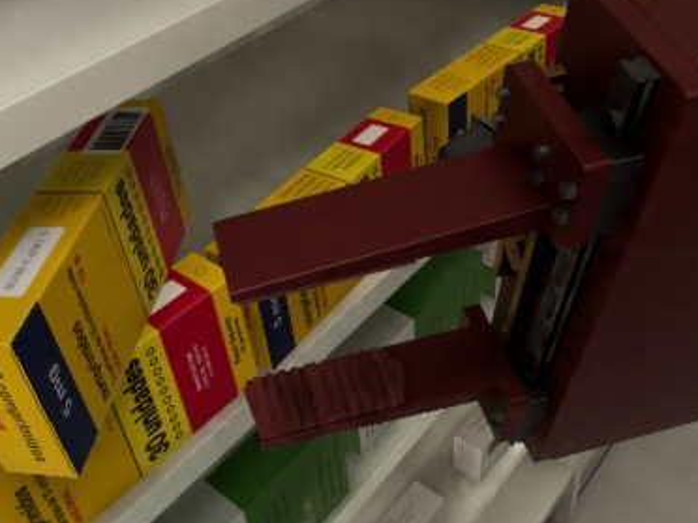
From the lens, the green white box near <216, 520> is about 33.6 cm away.
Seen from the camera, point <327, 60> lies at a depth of 51.3 cm.
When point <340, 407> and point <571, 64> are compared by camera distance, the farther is point <340, 407>.
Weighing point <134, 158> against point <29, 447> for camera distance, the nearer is point <29, 447>.
